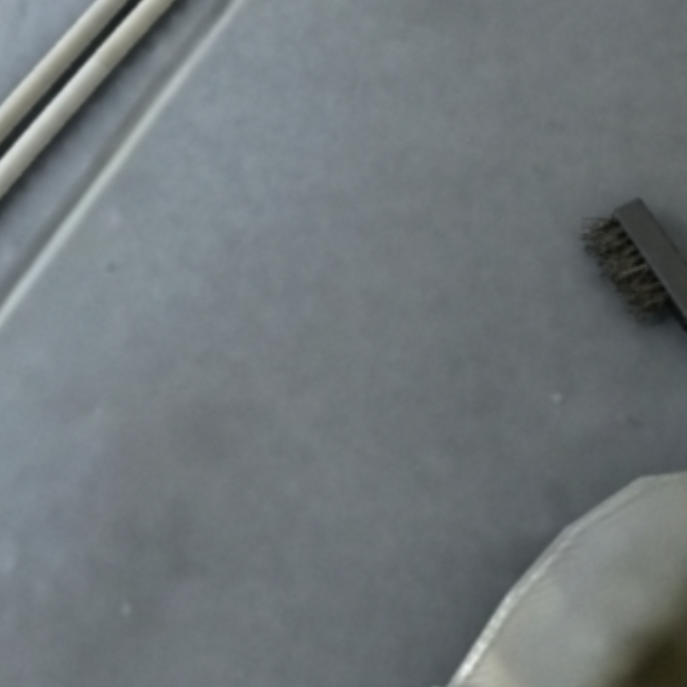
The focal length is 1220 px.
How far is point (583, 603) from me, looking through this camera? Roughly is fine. 30 cm.
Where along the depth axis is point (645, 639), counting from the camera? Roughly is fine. 29 cm.
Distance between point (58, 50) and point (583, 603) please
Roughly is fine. 29 cm.
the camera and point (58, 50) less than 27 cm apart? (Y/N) N.
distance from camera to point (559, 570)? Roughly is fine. 30 cm.
